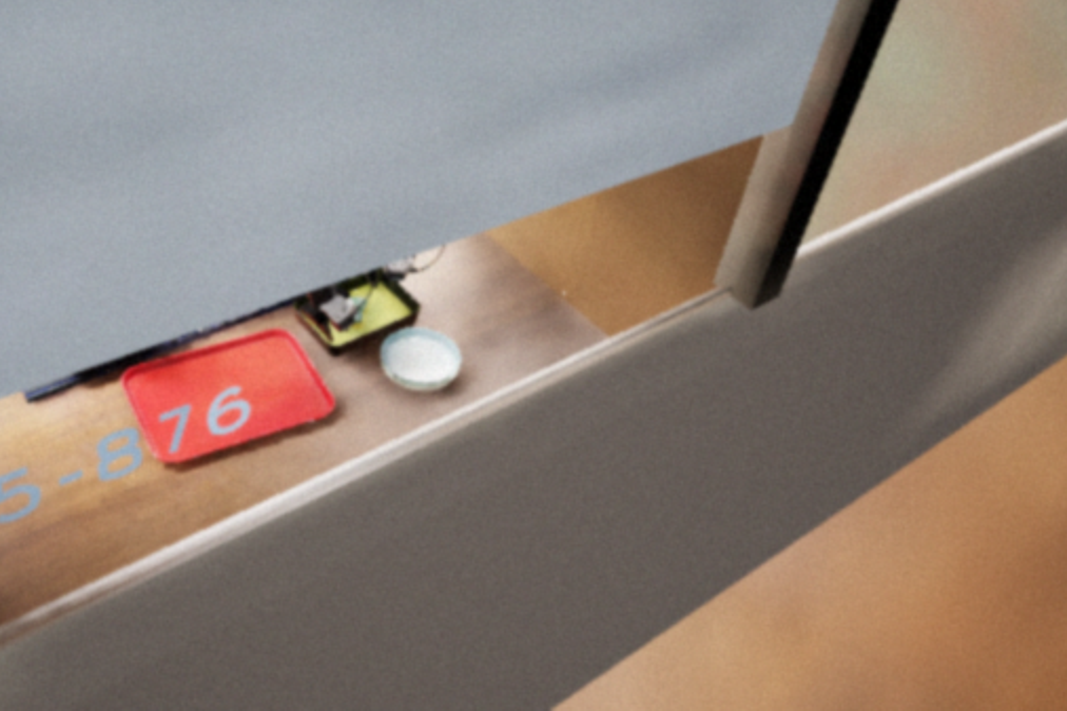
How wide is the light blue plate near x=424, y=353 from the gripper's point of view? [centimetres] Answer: 18 centimetres
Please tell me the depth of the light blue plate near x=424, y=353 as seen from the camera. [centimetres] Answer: 250 centimetres
